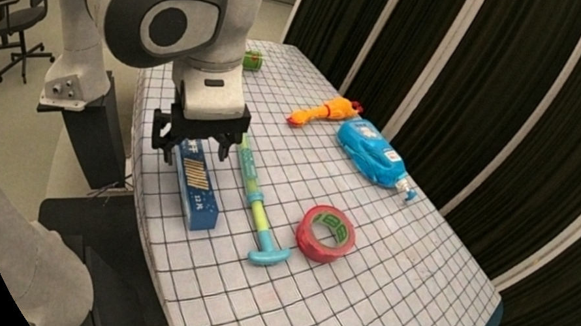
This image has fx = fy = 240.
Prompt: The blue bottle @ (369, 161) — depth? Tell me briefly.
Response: About 60.9 cm from the camera.

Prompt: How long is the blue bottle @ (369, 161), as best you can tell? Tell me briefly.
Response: Estimated 22.7 cm.

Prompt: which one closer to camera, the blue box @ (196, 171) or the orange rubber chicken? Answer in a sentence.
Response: The blue box is closest.

